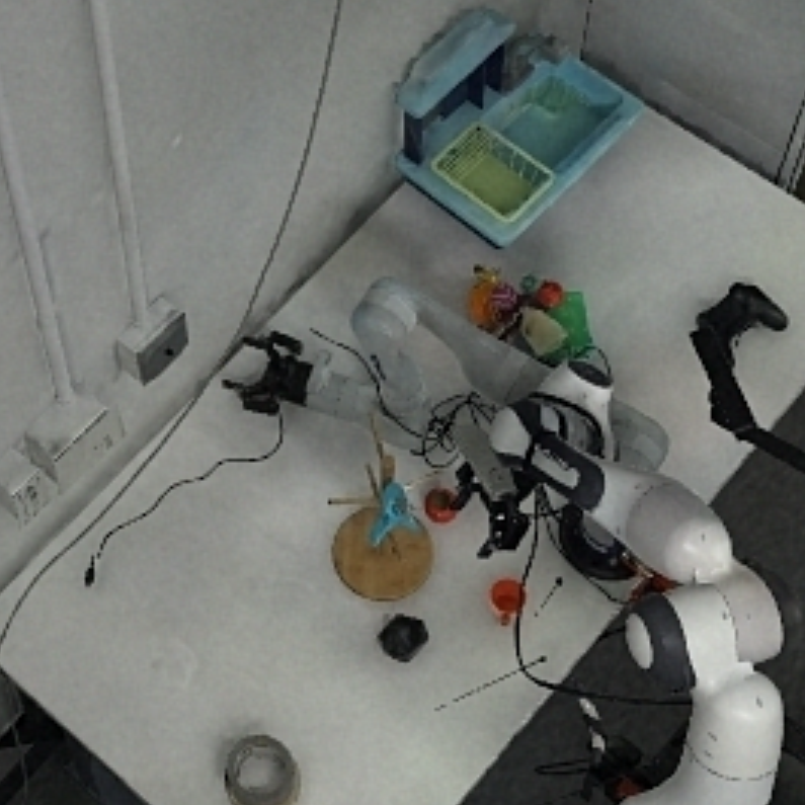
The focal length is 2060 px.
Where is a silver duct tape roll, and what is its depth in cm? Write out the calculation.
Position in the image: (250, 803)
Edge pixels: (227, 773), (293, 773)
Apparent size = 293 - 227 = 66 px
Physical size ~ 10.4 cm
Depth = focal length * physical size / apparent size = 2060 * 10.4 / 66 = 324.6 cm
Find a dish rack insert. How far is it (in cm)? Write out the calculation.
Position in the image: (478, 174)
Edge pixels: (452, 141), (534, 202)
Apparent size = sqrt((534 - 452)**2 + (202 - 141)**2) = 102 px
Physical size ~ 18.6 cm
Depth = focal length * physical size / apparent size = 2060 * 18.6 / 102 = 375.6 cm
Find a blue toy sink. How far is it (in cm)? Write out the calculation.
Position in the image: (520, 92)
Edge pixels: (424, 194), (567, 50)
Apparent size = sqrt((567 - 424)**2 + (194 - 50)**2) = 203 px
Physical size ~ 35.3 cm
Depth = focal length * physical size / apparent size = 2060 * 35.3 / 203 = 358.2 cm
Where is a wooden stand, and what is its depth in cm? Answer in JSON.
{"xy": [378, 572], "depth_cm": 332.1}
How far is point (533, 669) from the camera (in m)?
3.22
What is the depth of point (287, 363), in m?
3.51
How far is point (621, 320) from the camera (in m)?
3.55
